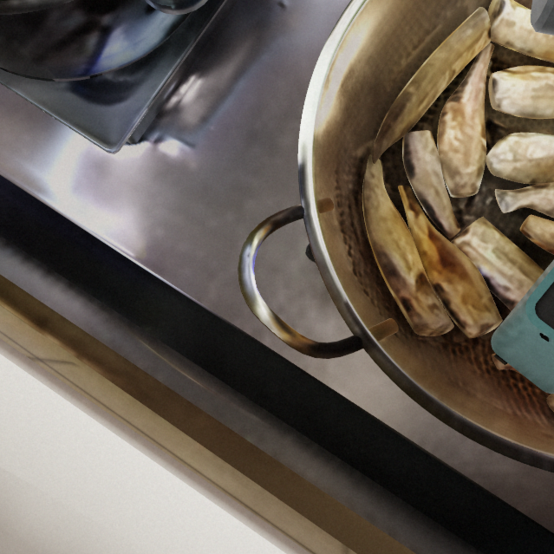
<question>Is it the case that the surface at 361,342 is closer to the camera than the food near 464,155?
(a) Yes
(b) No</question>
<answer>a</answer>
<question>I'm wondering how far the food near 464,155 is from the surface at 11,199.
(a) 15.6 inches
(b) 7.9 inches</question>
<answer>a</answer>
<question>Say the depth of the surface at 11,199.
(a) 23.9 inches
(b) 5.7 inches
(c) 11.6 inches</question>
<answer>a</answer>
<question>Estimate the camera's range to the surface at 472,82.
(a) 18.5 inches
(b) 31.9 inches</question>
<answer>a</answer>
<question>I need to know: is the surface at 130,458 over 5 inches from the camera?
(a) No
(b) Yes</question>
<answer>b</answer>
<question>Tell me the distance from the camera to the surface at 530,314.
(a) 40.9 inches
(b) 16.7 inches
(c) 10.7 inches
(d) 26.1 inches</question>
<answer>c</answer>
